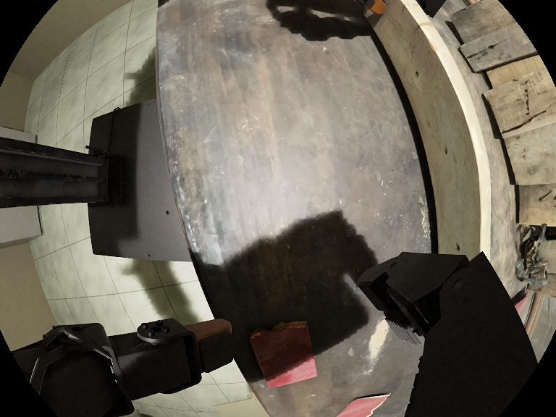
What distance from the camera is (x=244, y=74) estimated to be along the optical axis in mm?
174

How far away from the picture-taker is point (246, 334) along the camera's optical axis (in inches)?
7.45

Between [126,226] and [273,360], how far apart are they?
640mm

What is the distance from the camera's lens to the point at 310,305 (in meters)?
0.188

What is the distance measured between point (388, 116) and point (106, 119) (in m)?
0.867

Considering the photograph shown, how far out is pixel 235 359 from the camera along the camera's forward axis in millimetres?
191

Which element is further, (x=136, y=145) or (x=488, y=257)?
(x=136, y=145)

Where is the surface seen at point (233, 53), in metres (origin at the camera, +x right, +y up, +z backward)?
(-0.046, 0.161, -0.172)

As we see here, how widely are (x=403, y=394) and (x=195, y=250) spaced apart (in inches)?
15.66

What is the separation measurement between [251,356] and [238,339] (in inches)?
1.11

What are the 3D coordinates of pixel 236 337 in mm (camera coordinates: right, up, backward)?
(-44, -136, -189)

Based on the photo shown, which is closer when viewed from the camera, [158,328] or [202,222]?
[158,328]

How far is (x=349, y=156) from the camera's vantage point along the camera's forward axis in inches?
7.13

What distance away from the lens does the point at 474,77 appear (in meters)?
0.178

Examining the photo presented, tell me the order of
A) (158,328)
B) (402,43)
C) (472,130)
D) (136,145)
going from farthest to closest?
(136,145)
(402,43)
(472,130)
(158,328)

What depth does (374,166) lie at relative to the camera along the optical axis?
0.598 ft

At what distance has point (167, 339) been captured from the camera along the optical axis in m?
0.073
